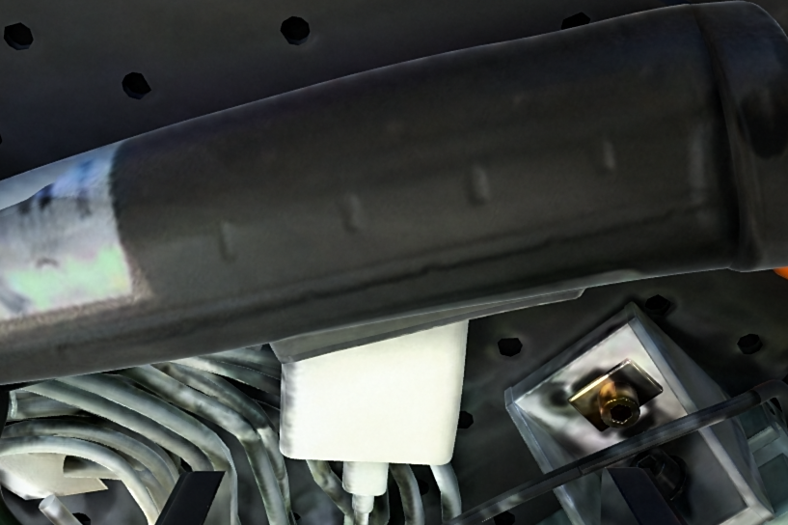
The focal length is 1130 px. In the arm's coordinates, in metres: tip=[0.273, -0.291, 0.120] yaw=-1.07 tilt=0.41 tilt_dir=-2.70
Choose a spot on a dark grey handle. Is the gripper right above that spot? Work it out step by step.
Dark grey handle: pixel (577, 149)
Going straight down, the gripper lands at: (416, 325)
Offset right in the picture ~ 0.027 m
Offset up in the picture ~ 0.053 m
Picture right, in the arm's axes = (cos(yaw), sin(yaw)) = (cos(-1.07), sin(-1.07)) = (0.480, -0.877)
Picture up, in the arm's axes = (-sin(yaw), cos(yaw)) = (0.877, 0.480)
Move = offset right * picture right + offset up * picture up = 0.027 * (0.480, -0.877) + 0.053 * (0.877, 0.480) = (0.059, 0.002) m
New position = tip + move = (0.273, -0.291) + (0.059, 0.002) = (0.332, -0.289) m
Distance to move = sqrt(0.059**2 + 0.002**2) = 0.059 m
Lined up (within 0.02 m)? 0.059 >= 0.02, so no
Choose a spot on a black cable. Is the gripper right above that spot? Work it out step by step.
Black cable: pixel (657, 438)
Going straight down, the gripper lands at: (416, 325)
Offset right in the picture ~ 0.051 m
Offset up in the picture ~ -0.021 m
Picture right, in the arm's axes = (cos(yaw), sin(yaw)) = (cos(-1.07), sin(-1.07)) = (0.480, -0.877)
Picture up, in the arm's axes = (-sin(yaw), cos(yaw)) = (0.877, 0.480)
Move = offset right * picture right + offset up * picture up = 0.051 * (0.480, -0.877) + (-0.021) * (0.877, 0.480) = (0.006, -0.055) m
New position = tip + move = (0.273, -0.291) + (0.006, -0.055) = (0.279, -0.346) m
Distance to move = sqrt(0.006**2 + (-0.055)**2) = 0.055 m
Lined up (within 0.02 m)? 0.055 >= 0.02, so no
